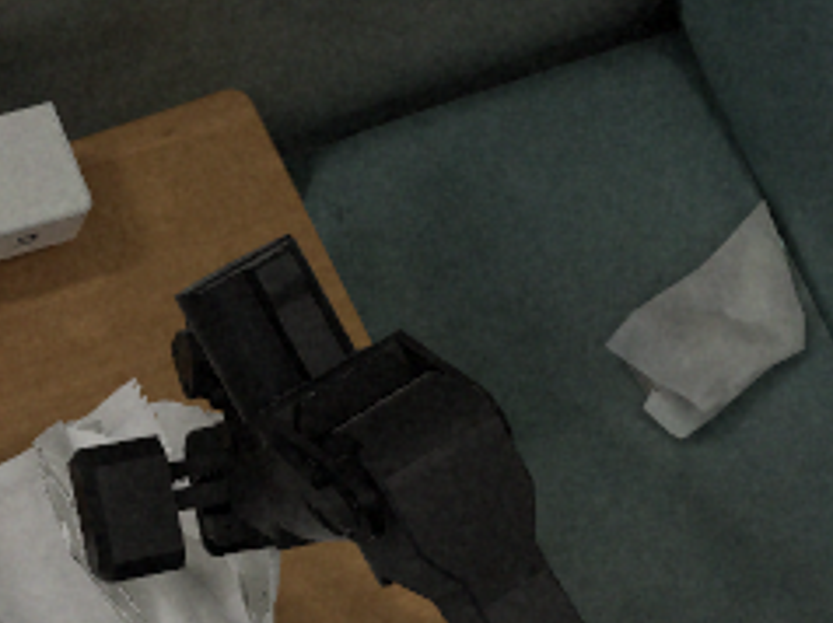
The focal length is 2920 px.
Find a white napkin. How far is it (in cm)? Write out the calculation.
Pixel: (701, 365)
Edge pixels: (682, 278), (763, 370)
Size in the image = sqrt((763 - 682)**2 + (370 - 278)**2) = 123 px
True size ~ 9.2 cm
Depth = focal length * true size / size in the image = 2920 * 9.2 / 123 = 218.4 cm
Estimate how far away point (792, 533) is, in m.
2.191
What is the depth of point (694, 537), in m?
2.164
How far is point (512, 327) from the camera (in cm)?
217.1
